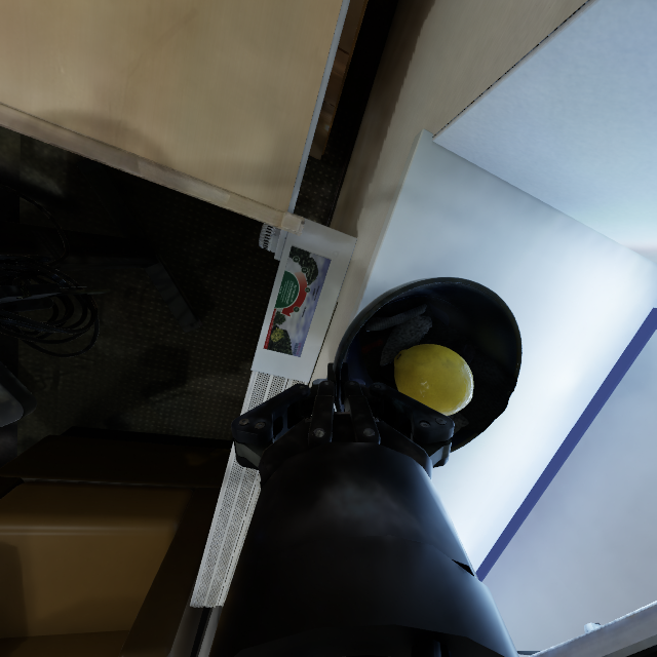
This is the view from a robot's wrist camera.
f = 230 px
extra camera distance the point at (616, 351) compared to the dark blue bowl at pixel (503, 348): 13.5 centimeters.
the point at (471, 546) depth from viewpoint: 45.2 centimeters.
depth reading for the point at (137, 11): 23.5 centimeters.
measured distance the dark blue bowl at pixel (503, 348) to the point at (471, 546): 48.5 centimeters.
